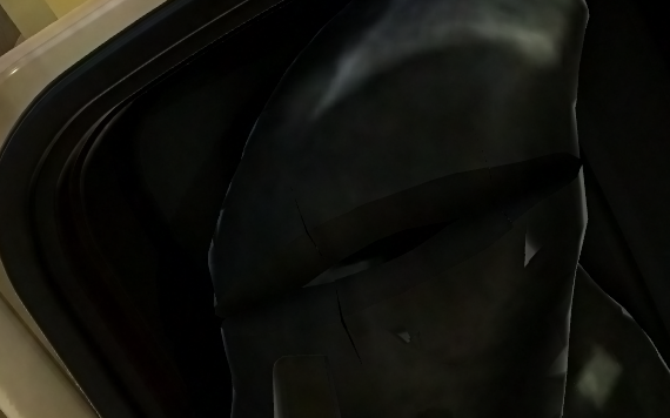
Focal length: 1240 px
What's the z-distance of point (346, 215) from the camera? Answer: From the lens, point (346, 215) is about 9 inches away.
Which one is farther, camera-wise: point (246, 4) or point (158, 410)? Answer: From the camera's viewpoint, the farther of point (246, 4) and point (158, 410) is point (158, 410).
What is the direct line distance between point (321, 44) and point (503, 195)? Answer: Point (503, 195) lies at a distance from point (321, 44) of about 2 inches.
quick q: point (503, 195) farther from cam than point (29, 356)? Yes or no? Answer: no
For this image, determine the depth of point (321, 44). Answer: Point (321, 44) sits 9 inches from the camera.
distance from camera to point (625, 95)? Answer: Measured from the camera, point (625, 95) is 10 inches away.
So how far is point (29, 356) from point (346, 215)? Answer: The actual distance between point (29, 356) and point (346, 215) is close to 4 inches.
